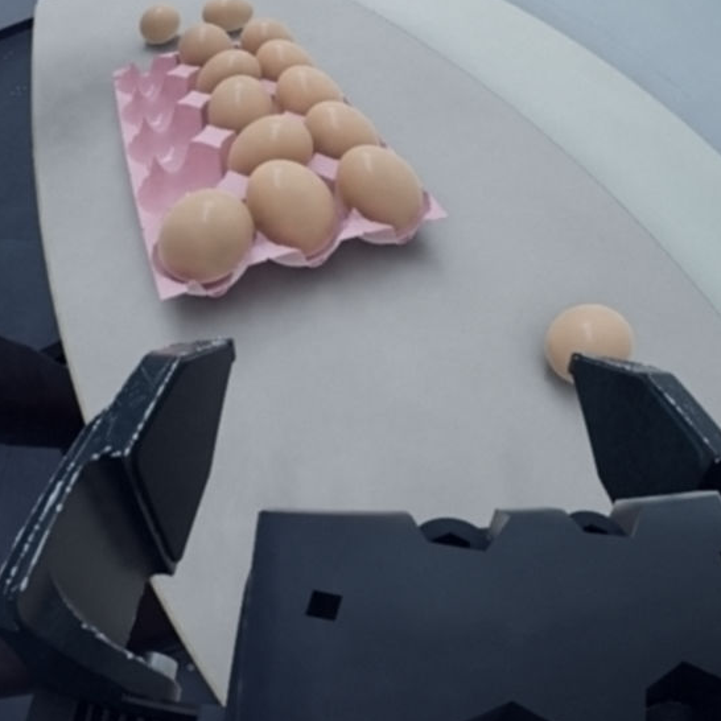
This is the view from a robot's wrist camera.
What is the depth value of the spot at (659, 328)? Around 255 millimetres.
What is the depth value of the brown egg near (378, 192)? Around 205 millimetres.
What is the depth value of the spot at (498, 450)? Around 196 millimetres.
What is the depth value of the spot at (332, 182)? Around 219 millimetres.
